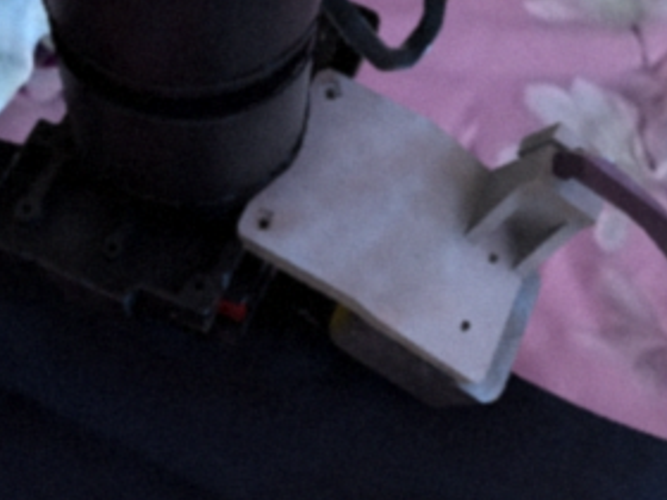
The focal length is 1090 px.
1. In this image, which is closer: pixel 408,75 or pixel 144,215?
pixel 144,215
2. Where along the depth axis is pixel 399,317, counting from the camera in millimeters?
about 254 millimeters
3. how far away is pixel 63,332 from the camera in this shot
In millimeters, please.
about 322 millimeters
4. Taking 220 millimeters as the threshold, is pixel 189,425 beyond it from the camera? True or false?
true
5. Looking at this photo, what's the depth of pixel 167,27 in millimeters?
about 187 millimeters
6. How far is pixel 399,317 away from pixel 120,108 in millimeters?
about 82 millimeters
